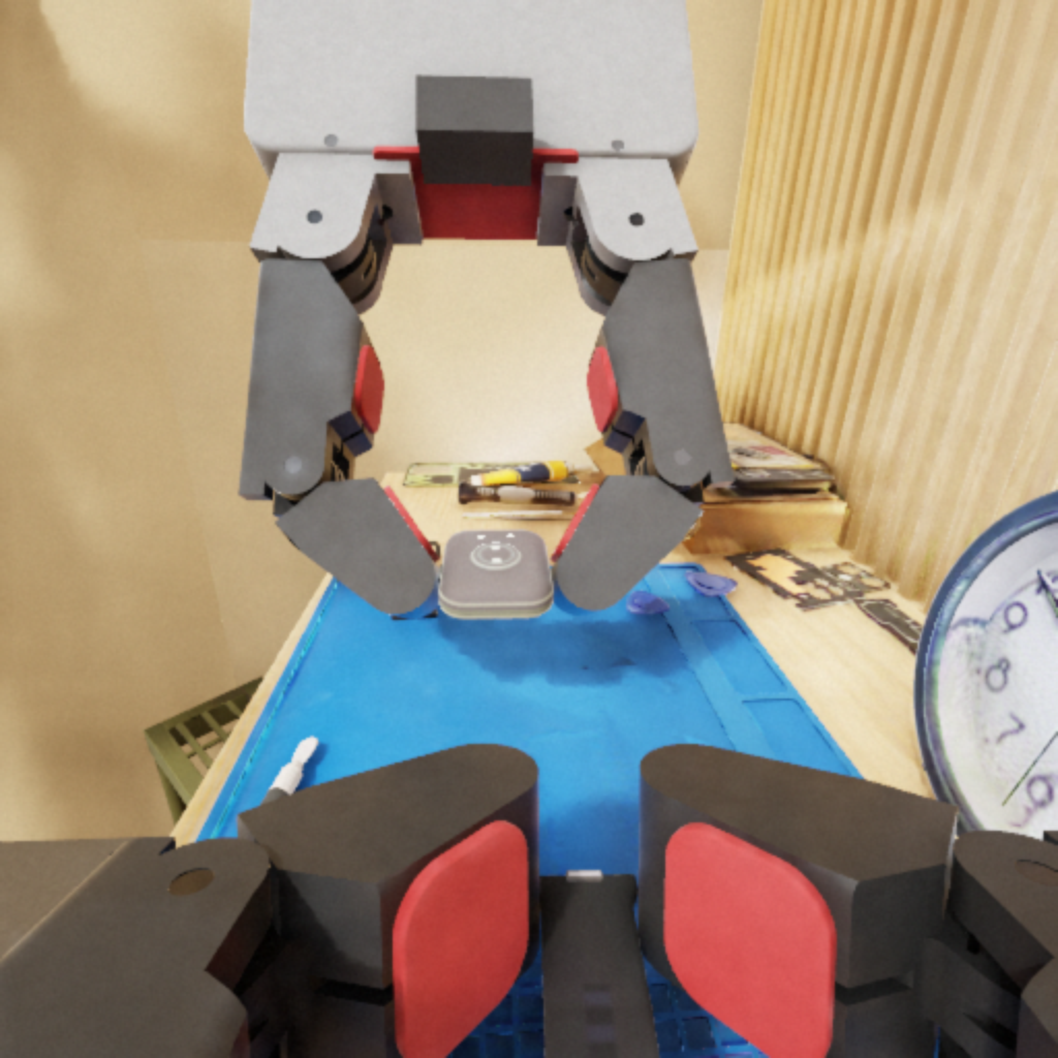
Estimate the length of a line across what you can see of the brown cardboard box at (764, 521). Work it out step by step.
Actual span ~ 3.6 cm
Edges: (764, 496), (765, 549)
Span in the image = sqrt((765 - 764)**2 + (549 - 496)**2) = 53 px
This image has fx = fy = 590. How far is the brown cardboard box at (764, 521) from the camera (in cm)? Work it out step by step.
Distance = focal length * actual span / span in the image = 590 * 3.6 / 53 = 40.1 cm
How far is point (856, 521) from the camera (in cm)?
39.5
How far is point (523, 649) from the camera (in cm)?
28.4
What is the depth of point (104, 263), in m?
0.581
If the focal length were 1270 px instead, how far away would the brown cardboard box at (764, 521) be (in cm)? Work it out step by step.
Distance = focal length * actual span / span in the image = 1270 * 3.6 / 53 = 86.3 cm
